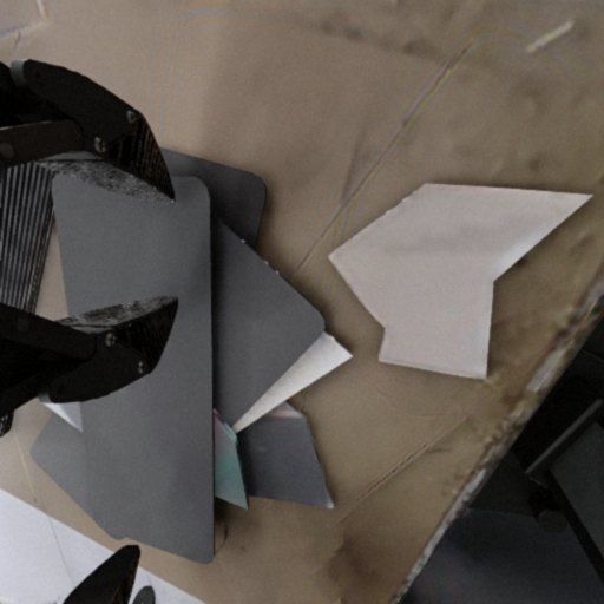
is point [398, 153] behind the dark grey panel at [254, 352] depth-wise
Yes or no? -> no
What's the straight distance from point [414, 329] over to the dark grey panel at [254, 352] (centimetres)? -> 10 cm
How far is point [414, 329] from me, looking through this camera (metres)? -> 0.19 m
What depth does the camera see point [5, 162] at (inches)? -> 3 in
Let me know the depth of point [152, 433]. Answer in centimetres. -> 25 cm
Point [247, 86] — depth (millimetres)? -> 191 mm
